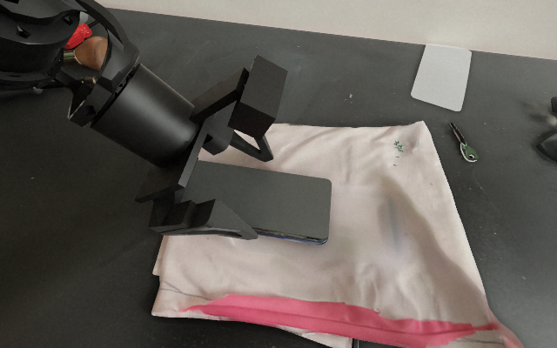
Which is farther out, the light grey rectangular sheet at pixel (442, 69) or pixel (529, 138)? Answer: light grey rectangular sheet at pixel (442, 69)
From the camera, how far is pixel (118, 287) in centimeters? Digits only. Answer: 25.7
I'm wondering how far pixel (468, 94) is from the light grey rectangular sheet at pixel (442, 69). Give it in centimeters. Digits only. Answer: 5.8
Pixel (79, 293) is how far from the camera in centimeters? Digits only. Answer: 25.3
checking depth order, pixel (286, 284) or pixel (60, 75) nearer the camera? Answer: pixel (60, 75)
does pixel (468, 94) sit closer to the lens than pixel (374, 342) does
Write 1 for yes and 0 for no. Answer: 0
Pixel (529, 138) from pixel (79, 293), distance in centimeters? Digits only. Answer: 55.5
